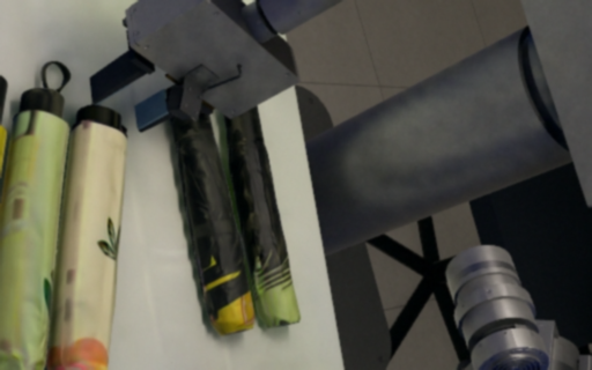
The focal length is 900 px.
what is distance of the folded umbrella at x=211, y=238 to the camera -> 0.905m
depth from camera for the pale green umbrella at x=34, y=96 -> 0.823m
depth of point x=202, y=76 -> 0.817m
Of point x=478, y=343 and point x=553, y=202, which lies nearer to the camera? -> point x=478, y=343
